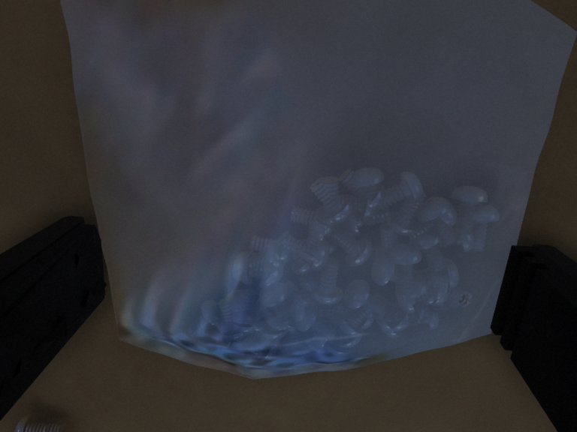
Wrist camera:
Input: Depth estimate for the point at (59, 224), please. [mm] Number only.
Output: 68
Input: Depth estimate for the point at (529, 247), please. [mm] Number only.
Output: 67
Input: Depth estimate for the point at (40, 363), please. [mm] Number only.
Output: 58
Input: Depth estimate for the point at (77, 280), please. [mm] Number only.
Output: 66
Input: Depth estimate for the point at (55, 227), please. [mm] Number only.
Output: 67
Input: Depth estimate for the point at (75, 222), please. [mm] Number only.
Output: 69
